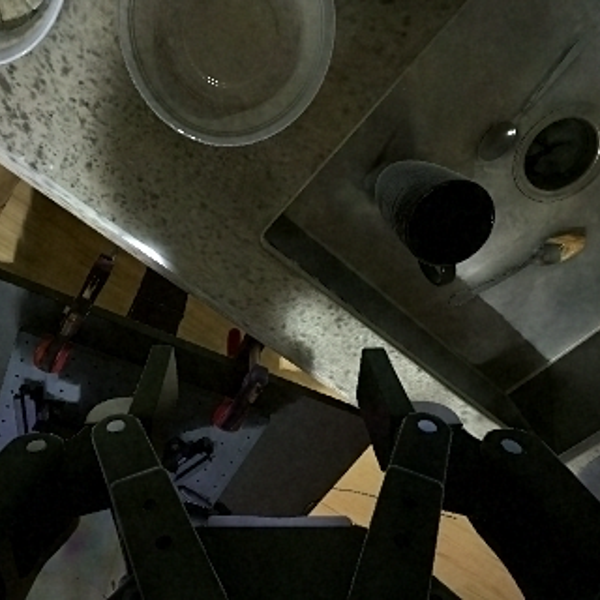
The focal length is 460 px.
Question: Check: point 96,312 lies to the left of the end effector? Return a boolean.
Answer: true

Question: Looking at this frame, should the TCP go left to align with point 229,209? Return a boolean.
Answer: true

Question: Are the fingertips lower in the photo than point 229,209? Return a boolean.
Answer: true

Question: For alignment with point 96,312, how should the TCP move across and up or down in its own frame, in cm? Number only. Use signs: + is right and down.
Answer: (-17.9, 13.6)

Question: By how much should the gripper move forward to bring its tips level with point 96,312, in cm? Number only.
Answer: 30.7

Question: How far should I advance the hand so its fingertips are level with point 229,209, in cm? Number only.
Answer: 28.3

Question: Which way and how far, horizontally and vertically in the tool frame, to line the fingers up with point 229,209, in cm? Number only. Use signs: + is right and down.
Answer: (-2.9, 1.6)

